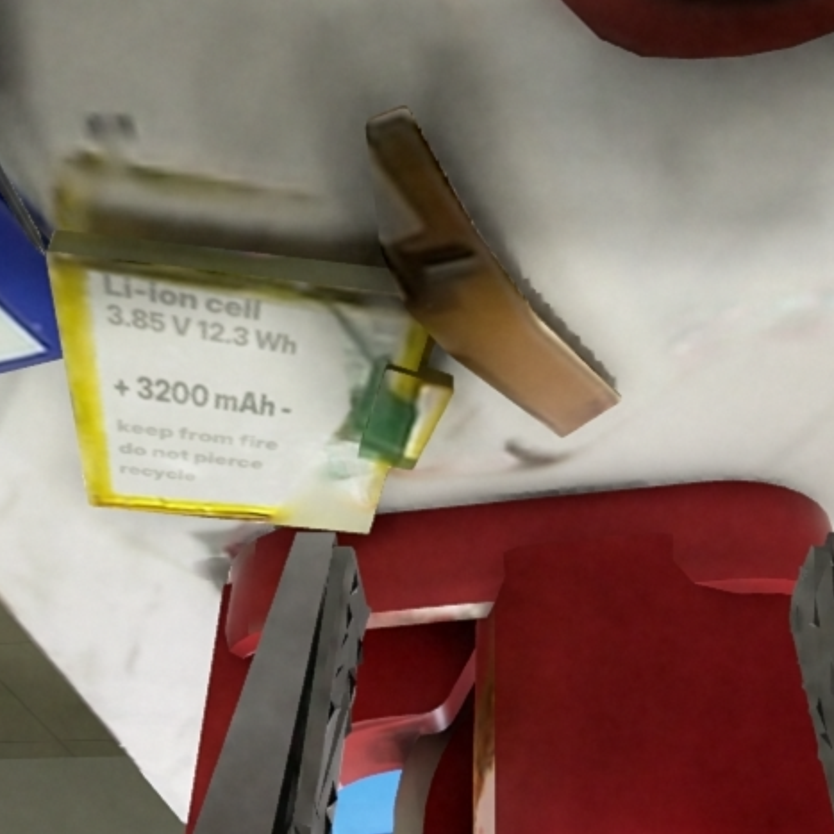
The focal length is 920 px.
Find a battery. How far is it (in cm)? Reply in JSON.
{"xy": [181, 343], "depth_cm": 16.2}
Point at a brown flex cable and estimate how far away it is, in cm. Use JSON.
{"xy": [472, 295], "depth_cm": 15.7}
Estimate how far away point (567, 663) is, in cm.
19.4
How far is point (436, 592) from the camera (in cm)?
21.0
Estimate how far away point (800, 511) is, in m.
0.222
